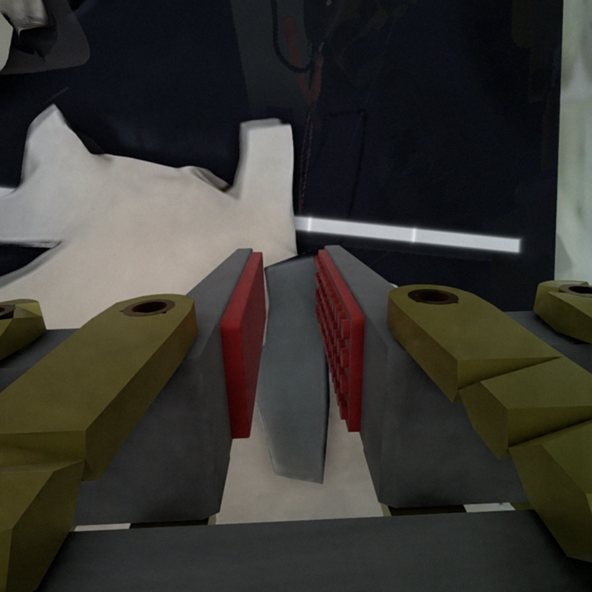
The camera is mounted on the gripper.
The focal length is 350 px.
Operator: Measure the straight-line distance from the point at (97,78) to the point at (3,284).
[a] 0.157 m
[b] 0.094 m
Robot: [b]
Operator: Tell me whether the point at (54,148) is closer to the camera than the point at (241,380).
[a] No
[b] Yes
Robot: [a]
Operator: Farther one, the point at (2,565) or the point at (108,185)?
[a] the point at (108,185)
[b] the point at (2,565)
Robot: [a]
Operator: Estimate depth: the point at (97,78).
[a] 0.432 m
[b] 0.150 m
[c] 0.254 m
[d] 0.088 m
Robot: [b]
